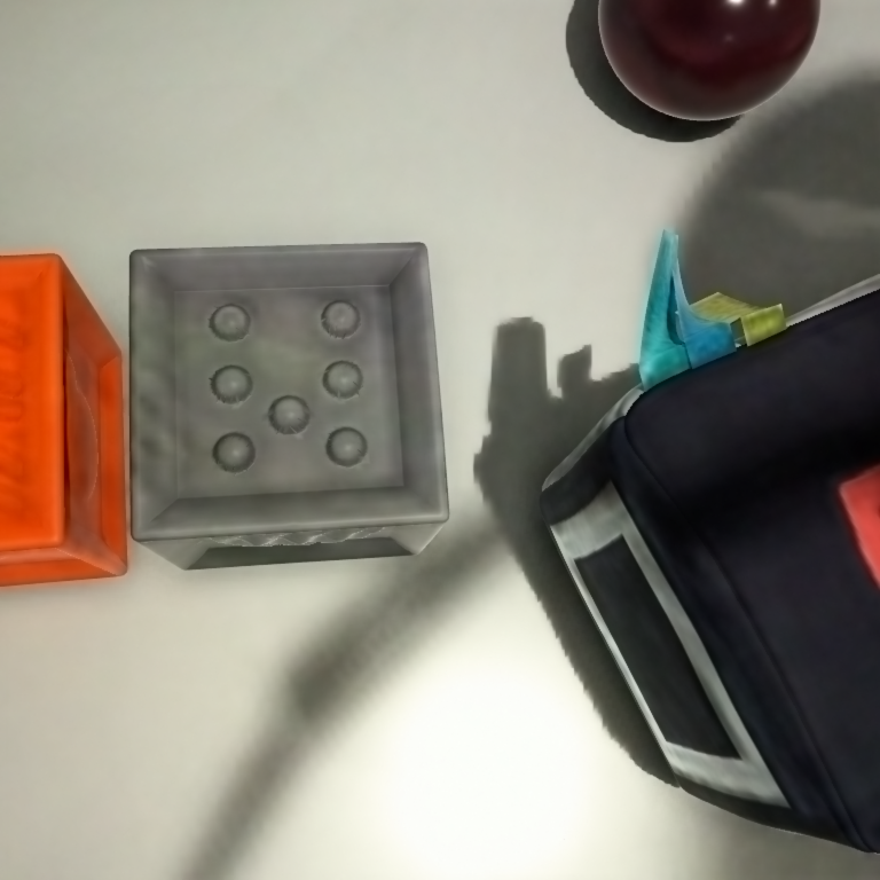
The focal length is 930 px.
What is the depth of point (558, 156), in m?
0.245
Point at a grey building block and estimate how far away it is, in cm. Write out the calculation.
Position in the image: (308, 460)
Edges: (129, 410), (440, 402)
Apparent size = √((440 − 129)² + (410 − 402)²) = 311 px
Physical size ≈ 5.5 cm
Depth = focal length × physical size ÷ apparent size = 930 × 5.5 ÷ 311 = 16.4 cm
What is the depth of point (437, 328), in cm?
23.0
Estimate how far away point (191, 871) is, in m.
0.195
